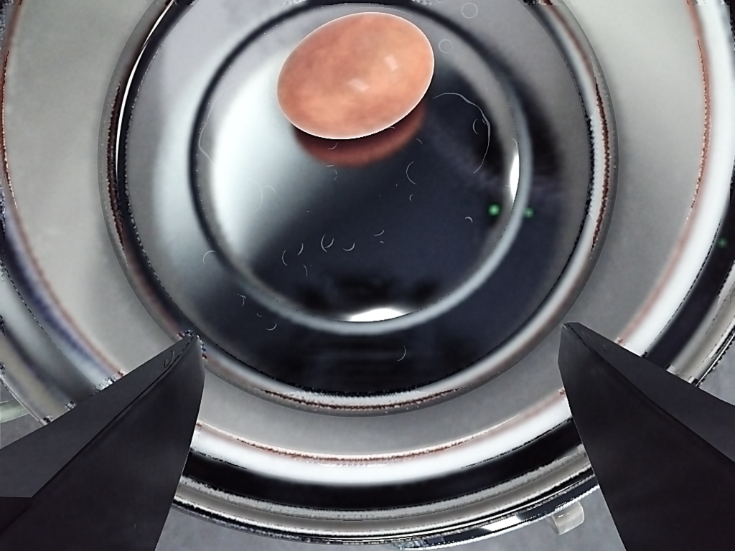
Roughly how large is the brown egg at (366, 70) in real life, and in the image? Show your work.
Real size ≈ 5.6 cm
Edges: (282, 112), (427, 40)
Size in pixels = sqrt((427 - 282)^2 + (112 - 40)^2) = 162 px
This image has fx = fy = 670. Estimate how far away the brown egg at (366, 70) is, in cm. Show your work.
Distance from the camera = focal length * real size / size in pixels = 670 * 5.6 / 162 = 23.2 cm
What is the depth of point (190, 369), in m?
0.126
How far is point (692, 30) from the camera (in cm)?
19.1
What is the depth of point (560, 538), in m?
0.298
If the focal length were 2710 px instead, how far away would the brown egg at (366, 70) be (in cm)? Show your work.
Distance from the camera = focal length * real size / size in pixels = 2710 * 5.6 / 162 = 93.7 cm
